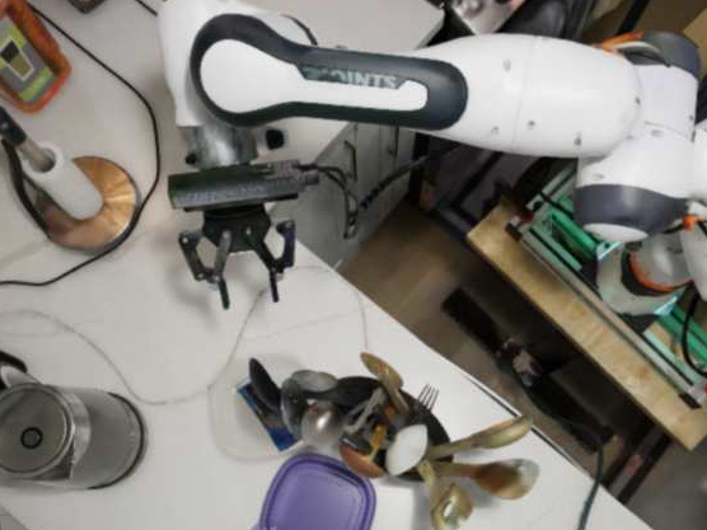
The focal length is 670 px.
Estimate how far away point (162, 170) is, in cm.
116.3
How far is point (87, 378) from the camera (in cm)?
109.6
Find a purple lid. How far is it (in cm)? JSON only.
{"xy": [298, 529], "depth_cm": 105.6}
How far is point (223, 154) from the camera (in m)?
0.733
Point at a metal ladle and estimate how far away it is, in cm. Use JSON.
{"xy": [322, 425], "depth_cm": 80.9}
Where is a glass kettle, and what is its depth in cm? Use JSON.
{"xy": [13, 428], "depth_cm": 84.5}
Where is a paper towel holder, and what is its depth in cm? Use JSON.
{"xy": [80, 205], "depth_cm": 107.5}
